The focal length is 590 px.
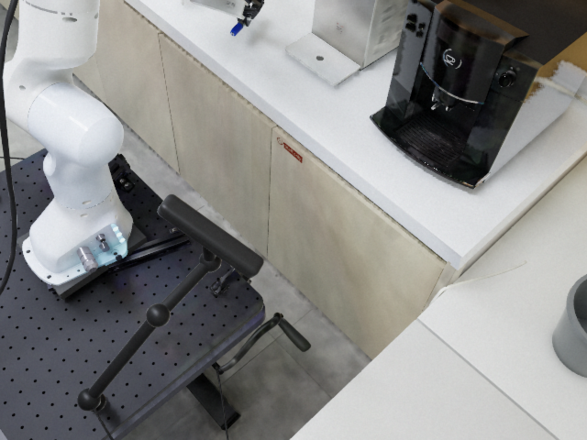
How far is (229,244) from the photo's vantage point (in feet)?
2.853

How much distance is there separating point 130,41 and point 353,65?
0.770 meters

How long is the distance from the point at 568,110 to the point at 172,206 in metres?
1.050

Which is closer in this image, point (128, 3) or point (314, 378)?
point (128, 3)

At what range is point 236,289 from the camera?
123.1cm

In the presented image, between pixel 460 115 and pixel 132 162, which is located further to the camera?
pixel 132 162

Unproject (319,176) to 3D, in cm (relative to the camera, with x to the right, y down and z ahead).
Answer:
(6.3, -10.5, 143.1)

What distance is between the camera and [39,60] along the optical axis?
874 millimetres

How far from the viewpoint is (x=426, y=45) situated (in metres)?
1.150

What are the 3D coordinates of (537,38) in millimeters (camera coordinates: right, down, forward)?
(444, -330, 1079)

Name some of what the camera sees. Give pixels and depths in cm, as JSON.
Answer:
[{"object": "light grey plate", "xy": [338, 63], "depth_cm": 145.7}, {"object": "black coffee machine", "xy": [513, 61], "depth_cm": 104.2}]

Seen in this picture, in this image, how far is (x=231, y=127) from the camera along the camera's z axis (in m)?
1.639

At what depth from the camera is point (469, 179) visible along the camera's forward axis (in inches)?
48.78

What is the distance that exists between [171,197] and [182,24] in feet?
2.809

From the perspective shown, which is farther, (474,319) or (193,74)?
(193,74)

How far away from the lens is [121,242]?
121.3cm

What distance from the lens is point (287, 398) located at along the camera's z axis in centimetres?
185.2

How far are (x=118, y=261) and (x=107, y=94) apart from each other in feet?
4.085
